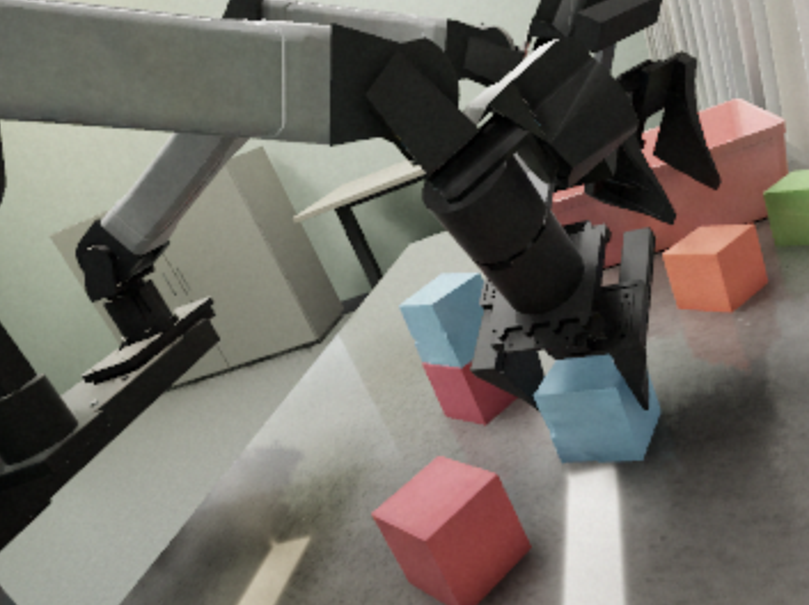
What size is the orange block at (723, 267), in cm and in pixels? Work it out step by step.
Real size ≈ 8.5 cm
Opposite edges: (669, 281), (762, 257)
Apparent size = √((762 - 669)² + (281 - 257)²) = 96 px
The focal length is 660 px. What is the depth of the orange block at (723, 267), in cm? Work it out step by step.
Distance from the camera = focal length · real size / apparent size = 660 · 8.5 / 96 = 58.4 cm
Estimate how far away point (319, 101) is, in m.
0.32
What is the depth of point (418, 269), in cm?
119.0
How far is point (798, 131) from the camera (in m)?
0.98
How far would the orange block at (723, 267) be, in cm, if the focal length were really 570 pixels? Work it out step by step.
Distance from the camera = focal length · real size / apparent size = 570 · 8.5 / 96 = 50.5 cm
